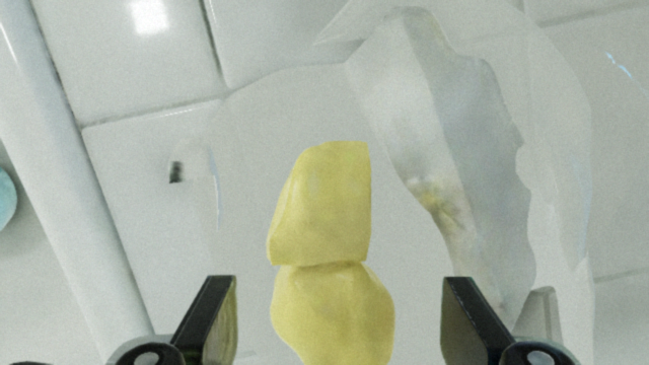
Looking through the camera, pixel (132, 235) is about 0.200 m away.
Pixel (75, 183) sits 0.189 m from the camera.
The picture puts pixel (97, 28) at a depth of 0.177 m.
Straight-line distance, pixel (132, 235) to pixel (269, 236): 0.062 m.
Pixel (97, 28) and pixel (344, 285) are 0.125 m apart.
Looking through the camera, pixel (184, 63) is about 0.182 m away.
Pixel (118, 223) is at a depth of 0.199 m.
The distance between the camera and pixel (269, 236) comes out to 0.176 m.
